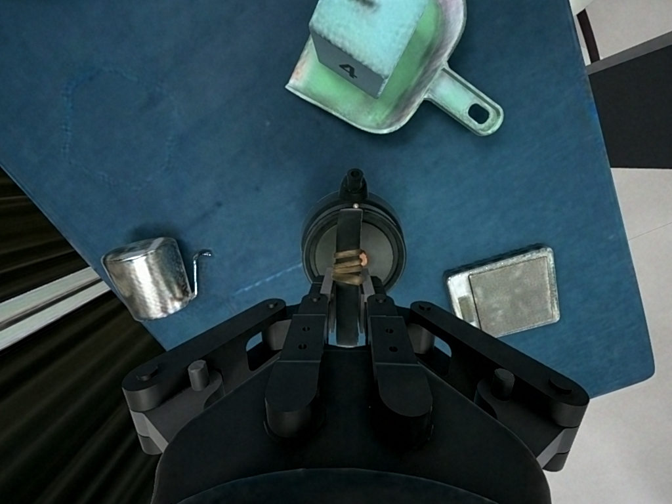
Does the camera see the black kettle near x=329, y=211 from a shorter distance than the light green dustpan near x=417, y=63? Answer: yes
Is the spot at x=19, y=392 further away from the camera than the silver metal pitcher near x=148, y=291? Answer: yes
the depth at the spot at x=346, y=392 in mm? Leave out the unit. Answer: 70
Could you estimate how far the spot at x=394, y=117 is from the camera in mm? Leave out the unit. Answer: 263
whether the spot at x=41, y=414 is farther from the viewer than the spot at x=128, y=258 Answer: yes
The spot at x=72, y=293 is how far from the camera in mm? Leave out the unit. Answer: 487
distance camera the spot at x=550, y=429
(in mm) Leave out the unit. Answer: 67
